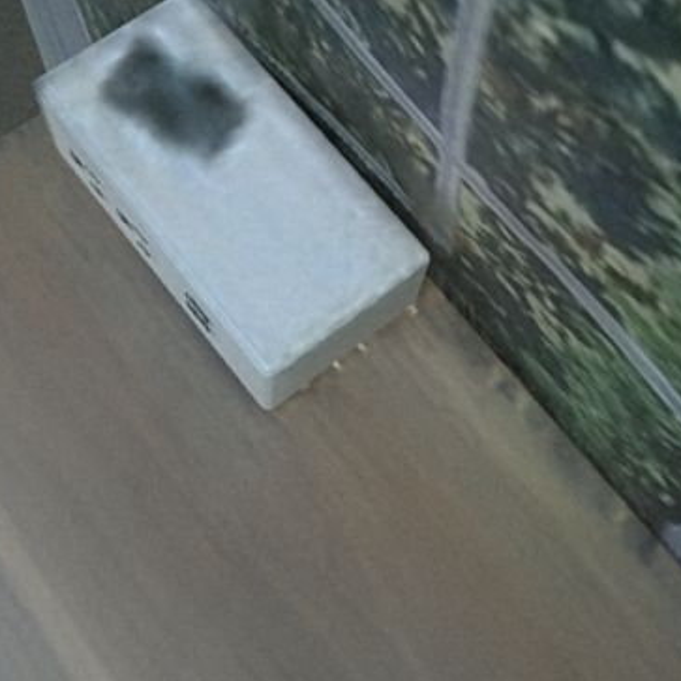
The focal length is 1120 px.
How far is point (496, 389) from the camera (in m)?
0.410
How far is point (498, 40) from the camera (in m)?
0.264
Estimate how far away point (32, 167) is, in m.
0.443
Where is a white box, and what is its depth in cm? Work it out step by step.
Location: (259, 276)
Edge pixels: (110, 33), (356, 344)
Size in pixels = sqrt((356 - 110)^2 + (344 - 33)^2) = 397 px
Actual size ≈ 14.4 cm
Depth = focal length * actual size / size in pixels = 1120 * 14.4 / 397 = 40.6 cm
